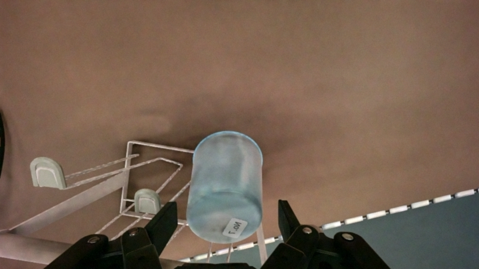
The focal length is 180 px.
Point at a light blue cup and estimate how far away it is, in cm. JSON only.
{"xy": [239, 175], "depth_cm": 15.8}
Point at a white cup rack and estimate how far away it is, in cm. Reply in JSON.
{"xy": [55, 175], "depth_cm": 13.6}
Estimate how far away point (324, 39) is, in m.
0.289
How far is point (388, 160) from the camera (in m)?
0.304
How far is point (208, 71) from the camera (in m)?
0.295
